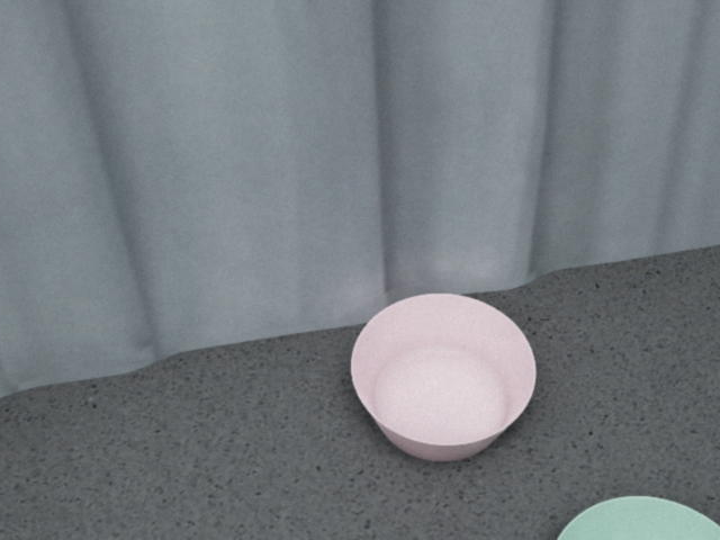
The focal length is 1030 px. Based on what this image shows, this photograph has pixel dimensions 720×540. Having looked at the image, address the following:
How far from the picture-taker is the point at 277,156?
62.2 cm

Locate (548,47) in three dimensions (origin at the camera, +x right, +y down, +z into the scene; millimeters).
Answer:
(114, -135, 624)

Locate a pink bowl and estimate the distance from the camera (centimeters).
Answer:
(440, 395), 67.8 centimeters

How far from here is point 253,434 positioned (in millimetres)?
664

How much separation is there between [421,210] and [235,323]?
14.7cm

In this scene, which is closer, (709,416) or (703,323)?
(709,416)

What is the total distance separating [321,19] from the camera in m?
0.567

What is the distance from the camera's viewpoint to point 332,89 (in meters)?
0.596

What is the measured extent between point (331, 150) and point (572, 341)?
0.221 metres

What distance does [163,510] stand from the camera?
2.068 ft

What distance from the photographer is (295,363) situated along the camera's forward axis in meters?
0.700

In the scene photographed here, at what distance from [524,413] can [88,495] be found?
282 mm

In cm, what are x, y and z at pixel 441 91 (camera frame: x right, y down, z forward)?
(5.0, -10.9, 62.9)

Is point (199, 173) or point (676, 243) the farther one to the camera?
point (676, 243)

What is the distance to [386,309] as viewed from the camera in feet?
2.204

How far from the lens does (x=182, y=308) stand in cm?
68.4

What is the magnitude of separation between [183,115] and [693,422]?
1.232 ft
